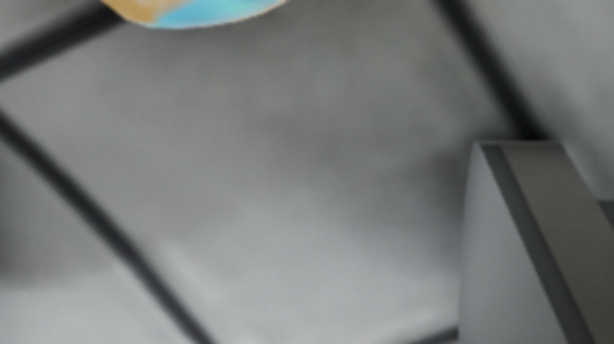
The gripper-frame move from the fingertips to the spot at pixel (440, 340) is 2.0 centimetres to the right, 1.5 centimetres down and 1.2 centimetres forward.
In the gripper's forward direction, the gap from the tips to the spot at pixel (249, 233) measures 0.8 centimetres.
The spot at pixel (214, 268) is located 1.1 centimetres from the end effector's fingertips.
